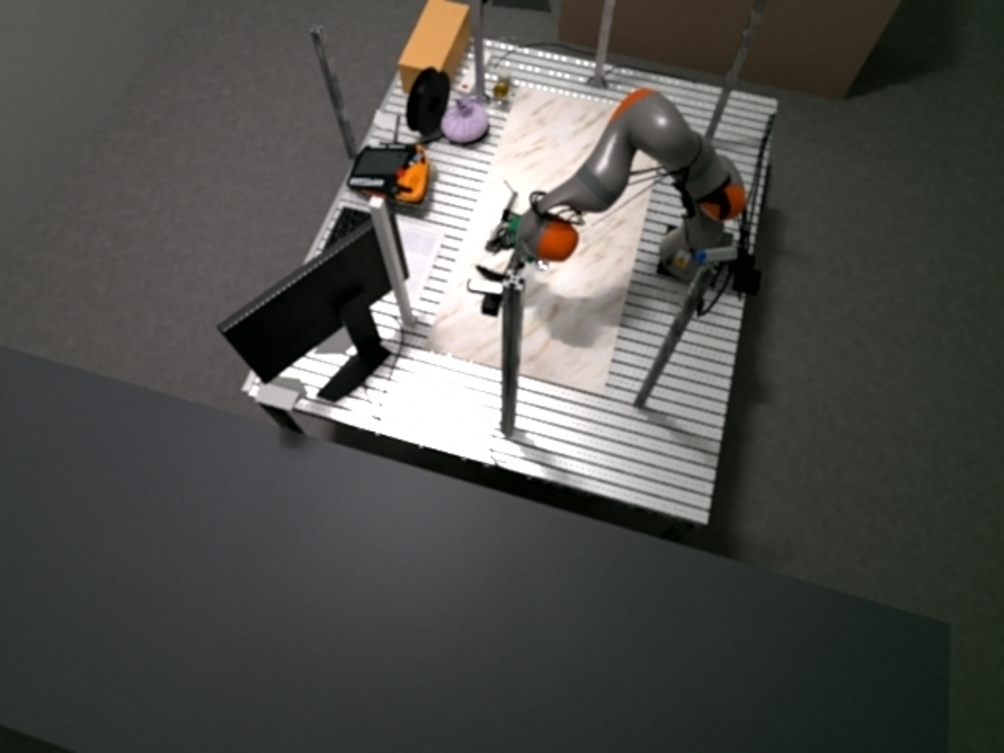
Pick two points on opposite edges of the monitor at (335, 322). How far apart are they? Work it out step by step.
True size ≈ 46.8 cm
Edges: (257, 377), (390, 284)
Apparent size = √((390 − 257)² + (377 − 284)²) = 162 px
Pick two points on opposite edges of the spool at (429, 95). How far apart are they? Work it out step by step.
True size ≈ 21.3 cm
Edges: (417, 131), (437, 72)
Apparent size = √((437 − 417)² + (131 − 72)²) = 62 px
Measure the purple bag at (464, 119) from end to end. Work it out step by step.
True size ≈ 18.1 cm
Edges: (442, 131), (485, 109)
Apparent size = √((485 − 442)² + (131 − 109)²) = 48 px
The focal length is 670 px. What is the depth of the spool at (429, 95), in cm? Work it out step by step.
Distance from the camera = focal length × true size / apparent size = 670 × 21.3 / 62 = 230.2 cm
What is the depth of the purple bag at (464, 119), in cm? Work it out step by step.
Distance from the camera = focal length × true size / apparent size = 670 × 18.1 / 48 = 252.6 cm
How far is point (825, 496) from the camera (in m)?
2.734
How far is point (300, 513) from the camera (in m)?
1.967
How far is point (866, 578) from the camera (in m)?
2.605
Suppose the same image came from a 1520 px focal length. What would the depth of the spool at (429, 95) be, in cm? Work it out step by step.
Distance from the camera = focal length × true size / apparent size = 1520 × 21.3 / 62 = 522.2 cm
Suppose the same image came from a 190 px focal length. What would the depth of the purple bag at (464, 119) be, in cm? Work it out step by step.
Distance from the camera = focal length × true size / apparent size = 190 × 18.1 / 48 = 71.6 cm
